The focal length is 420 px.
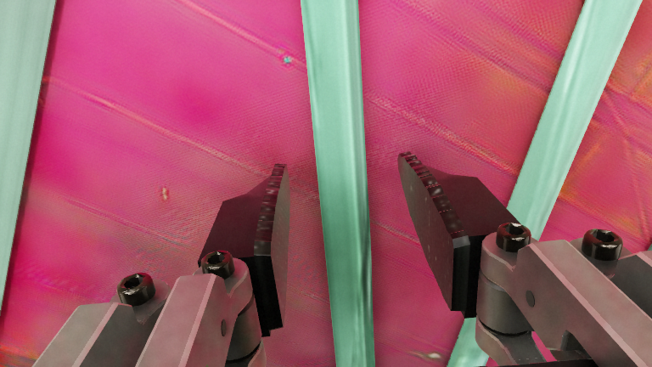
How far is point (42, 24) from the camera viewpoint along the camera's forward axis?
12.1cm

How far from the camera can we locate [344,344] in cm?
17.5

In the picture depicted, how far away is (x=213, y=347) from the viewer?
2.21 inches

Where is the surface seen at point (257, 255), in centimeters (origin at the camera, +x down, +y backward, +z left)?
(1.3, -7.8, 1.3)

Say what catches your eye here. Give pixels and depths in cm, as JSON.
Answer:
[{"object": "green strip", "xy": [338, 57], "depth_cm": 12.7}]

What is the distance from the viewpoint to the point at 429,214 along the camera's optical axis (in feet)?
0.32

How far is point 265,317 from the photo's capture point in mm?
85

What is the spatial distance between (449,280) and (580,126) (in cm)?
9.0

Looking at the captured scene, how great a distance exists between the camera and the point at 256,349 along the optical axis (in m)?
0.08

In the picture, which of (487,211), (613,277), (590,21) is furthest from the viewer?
(590,21)

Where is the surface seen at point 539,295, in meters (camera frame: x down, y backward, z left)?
(0.016, -0.059, -0.030)

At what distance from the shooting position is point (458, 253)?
3.13 inches

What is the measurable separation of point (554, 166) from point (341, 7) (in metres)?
0.09

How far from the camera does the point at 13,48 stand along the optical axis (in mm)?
123

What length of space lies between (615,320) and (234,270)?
0.180 feet

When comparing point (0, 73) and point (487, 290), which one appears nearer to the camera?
point (487, 290)
